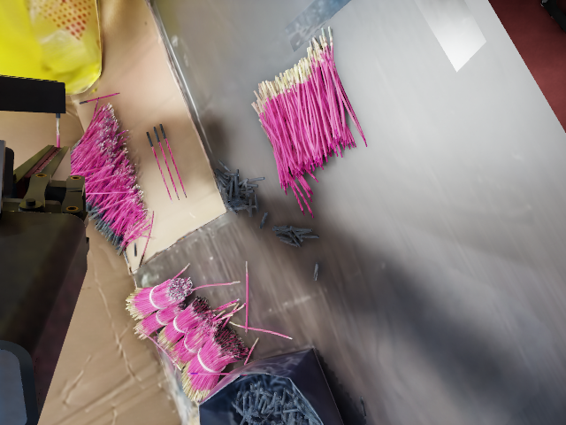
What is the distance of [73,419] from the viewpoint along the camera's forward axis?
47.7cm

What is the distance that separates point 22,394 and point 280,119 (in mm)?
294

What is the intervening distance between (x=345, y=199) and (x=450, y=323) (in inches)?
5.62

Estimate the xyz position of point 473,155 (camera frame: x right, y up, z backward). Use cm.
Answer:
(15.0, 4.5, -30.8)

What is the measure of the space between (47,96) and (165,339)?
1.134 ft

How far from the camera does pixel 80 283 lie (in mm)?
199

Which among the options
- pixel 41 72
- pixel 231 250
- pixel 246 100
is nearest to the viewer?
pixel 246 100

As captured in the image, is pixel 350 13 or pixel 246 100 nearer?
pixel 350 13

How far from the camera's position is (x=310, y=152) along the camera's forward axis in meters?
0.369

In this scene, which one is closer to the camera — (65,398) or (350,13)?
(350,13)

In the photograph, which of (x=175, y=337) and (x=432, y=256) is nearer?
(x=432, y=256)

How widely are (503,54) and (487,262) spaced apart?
0.158 m

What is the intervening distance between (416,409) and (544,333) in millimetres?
138

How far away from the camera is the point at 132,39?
49.1cm

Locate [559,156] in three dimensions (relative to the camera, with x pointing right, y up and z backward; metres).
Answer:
(0.196, 0.040, -0.278)

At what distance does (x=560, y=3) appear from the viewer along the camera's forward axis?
2.575 feet

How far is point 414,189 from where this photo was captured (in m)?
0.338

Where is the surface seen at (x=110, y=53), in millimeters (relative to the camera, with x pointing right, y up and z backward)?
(-227, 210, -518)

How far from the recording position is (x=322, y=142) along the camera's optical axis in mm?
362

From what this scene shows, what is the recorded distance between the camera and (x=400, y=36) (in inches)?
12.69

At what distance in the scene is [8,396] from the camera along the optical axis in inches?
5.07

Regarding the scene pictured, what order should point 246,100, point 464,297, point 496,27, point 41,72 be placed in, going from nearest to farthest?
point 496,27
point 464,297
point 246,100
point 41,72

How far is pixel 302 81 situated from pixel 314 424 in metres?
0.354
